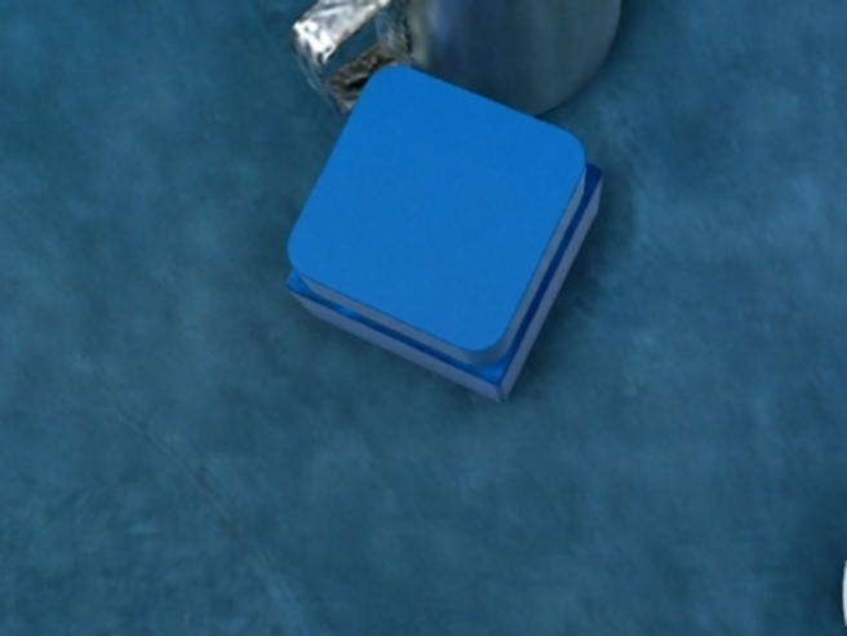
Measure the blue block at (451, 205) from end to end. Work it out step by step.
Actual span ≈ 7.3 cm
Endpoints: (383, 348), (500, 103)
Apparent span = √((500 − 383)² + (348 − 103)²) = 272 px
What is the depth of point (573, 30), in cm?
29.0
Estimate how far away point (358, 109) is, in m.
0.278
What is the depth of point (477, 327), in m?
0.264
